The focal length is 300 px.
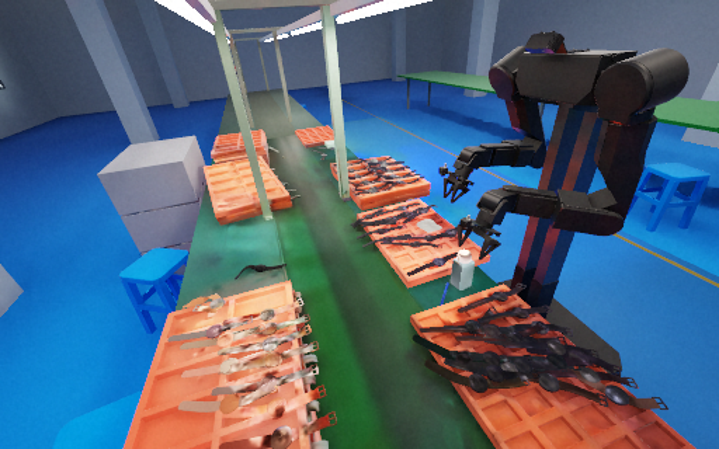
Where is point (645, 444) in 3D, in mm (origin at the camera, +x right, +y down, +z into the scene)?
(560, 431, 596)

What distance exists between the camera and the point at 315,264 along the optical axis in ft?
3.922

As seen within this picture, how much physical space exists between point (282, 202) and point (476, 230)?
39.96 inches

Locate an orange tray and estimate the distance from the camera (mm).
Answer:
(152, 414), 663 mm

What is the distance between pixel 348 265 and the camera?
1174 mm

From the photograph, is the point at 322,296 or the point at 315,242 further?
the point at 315,242

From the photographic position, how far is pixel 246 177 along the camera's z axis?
5.959 ft

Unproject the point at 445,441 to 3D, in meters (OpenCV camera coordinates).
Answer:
(0.184, 0.462, 0.648)

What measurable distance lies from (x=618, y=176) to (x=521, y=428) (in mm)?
656

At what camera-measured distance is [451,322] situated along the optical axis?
89.4cm

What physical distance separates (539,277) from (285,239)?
3.492 ft

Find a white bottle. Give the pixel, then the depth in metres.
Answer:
(461, 278), 0.993 metres

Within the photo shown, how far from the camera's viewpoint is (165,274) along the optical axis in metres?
1.661

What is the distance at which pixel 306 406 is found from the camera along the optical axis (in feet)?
2.250

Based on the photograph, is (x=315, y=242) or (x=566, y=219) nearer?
(x=566, y=219)

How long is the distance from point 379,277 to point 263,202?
2.465 ft

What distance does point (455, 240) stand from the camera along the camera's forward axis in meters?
1.234

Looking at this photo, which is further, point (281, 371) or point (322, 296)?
point (322, 296)

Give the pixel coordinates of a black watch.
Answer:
[559,359]

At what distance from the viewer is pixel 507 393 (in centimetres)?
69.6
